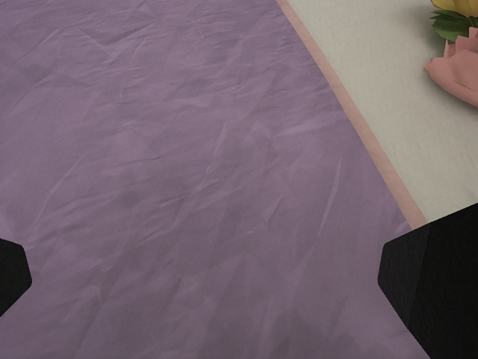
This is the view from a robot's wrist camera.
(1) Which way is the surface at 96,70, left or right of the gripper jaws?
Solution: Easy: left.
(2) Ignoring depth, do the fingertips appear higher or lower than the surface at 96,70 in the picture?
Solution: The fingertips are lower in the picture.
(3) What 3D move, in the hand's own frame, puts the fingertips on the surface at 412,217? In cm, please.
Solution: Shift 9.9 centimetres to the right, 3.4 centimetres down and 7.8 centimetres forward.
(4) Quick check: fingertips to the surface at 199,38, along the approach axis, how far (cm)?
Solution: Roughly 19.2 centimetres.
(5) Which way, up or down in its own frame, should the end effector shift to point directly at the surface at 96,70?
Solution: In the tool frame, pointing straight at the surface at 96,70 requires the gripper to move up.
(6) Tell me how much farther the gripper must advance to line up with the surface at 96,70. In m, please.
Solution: Close to 0.162 metres.
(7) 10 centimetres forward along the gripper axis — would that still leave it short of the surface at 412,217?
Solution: No.
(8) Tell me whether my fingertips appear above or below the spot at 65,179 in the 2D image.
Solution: The fingertips appear below the spot at 65,179 in the 2D image.
